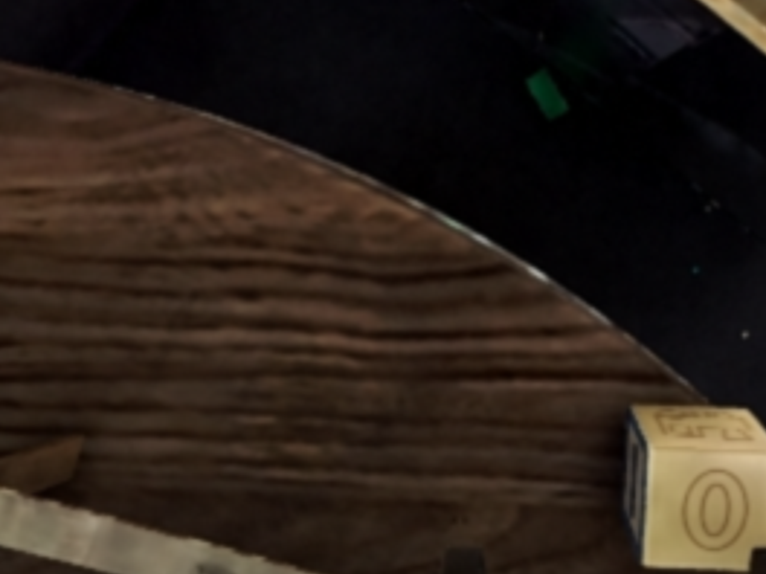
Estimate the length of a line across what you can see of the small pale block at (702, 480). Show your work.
Physical size ≈ 4.0 cm
Opposite edges: (699, 567), (706, 406)
Apparent size = √((706 - 699)² + (567 - 406)²) = 161 px
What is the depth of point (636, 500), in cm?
22.1
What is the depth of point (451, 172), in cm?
123.9
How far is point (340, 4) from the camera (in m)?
1.21
